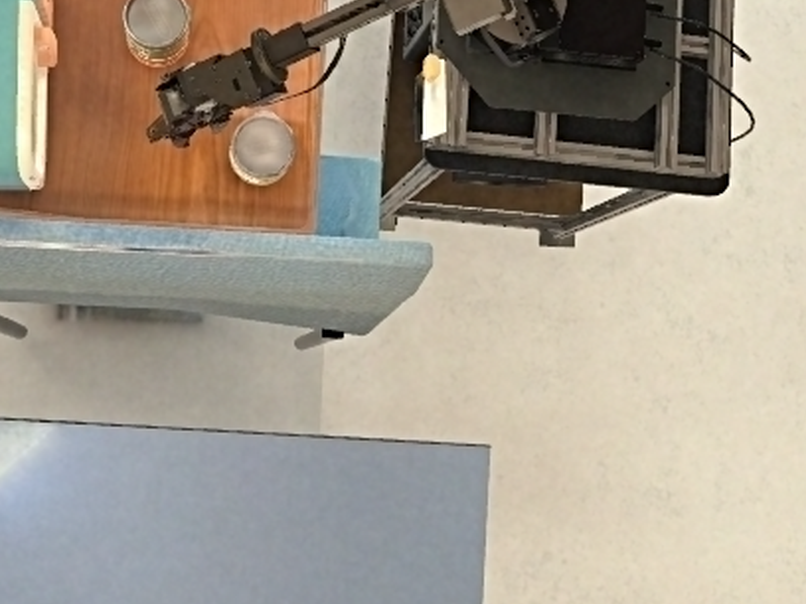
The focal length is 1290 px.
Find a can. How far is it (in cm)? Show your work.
Position in the image: (261, 135)
Edge pixels: (237, 174), (287, 124)
Span in the image = √((287 − 237)² + (174 − 124)²) = 71 px
Actual span ≈ 7.4 cm
Depth = focal length × actual span ÷ span in the image = 1290 × 7.4 ÷ 71 = 134.5 cm
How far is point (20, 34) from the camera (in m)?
1.19
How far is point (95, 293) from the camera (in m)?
1.41
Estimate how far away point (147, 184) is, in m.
1.34
